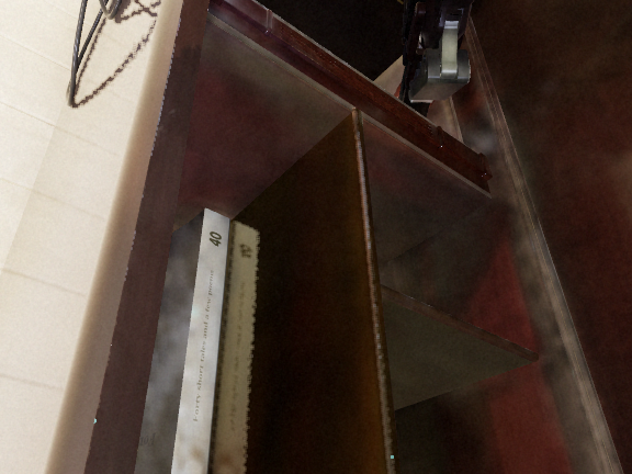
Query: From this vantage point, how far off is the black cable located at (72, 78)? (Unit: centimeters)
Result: 38.1 cm.
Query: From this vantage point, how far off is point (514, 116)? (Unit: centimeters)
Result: 39.8 cm.
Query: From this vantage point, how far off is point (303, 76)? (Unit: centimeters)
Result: 29.2 cm.
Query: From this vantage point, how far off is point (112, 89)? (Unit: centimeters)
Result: 26.5 cm.
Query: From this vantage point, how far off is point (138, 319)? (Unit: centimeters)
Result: 15.1 cm.
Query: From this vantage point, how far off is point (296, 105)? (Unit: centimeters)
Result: 30.4 cm.
